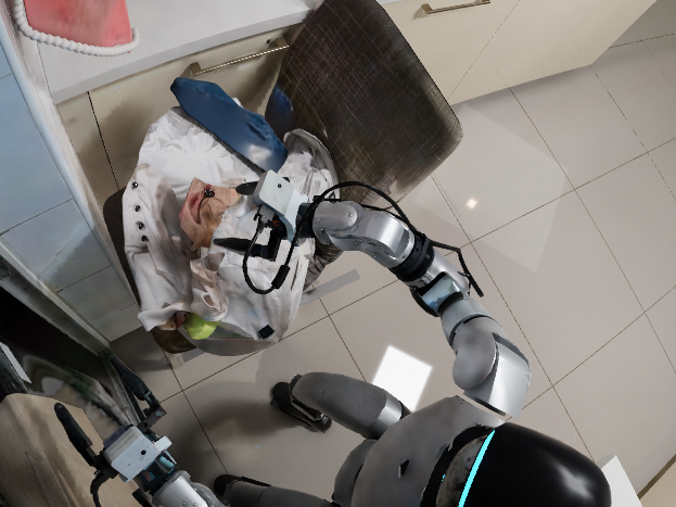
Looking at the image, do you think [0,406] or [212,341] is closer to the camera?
[0,406]

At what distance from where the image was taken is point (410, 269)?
0.709 m

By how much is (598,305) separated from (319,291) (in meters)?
1.088

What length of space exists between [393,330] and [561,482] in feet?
4.488

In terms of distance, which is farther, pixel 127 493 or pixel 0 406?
pixel 127 493

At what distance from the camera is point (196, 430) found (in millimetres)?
1484

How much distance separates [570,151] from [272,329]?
174.2cm

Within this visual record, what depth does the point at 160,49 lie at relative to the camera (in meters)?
0.911

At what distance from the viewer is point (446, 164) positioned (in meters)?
1.962

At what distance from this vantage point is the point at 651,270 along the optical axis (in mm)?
2032

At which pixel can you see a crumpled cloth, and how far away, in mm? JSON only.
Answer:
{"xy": [153, 216], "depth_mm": 831}

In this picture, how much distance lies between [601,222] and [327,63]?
60.06 inches

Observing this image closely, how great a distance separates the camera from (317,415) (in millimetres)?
1203

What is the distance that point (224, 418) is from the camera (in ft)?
4.961

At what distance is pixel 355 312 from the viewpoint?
1703 millimetres

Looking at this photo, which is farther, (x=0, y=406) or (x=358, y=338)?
(x=358, y=338)

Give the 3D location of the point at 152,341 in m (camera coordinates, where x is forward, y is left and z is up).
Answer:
(1.541, 0.560, -0.255)

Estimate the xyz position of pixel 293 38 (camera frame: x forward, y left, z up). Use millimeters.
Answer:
(1065, 101, 446)
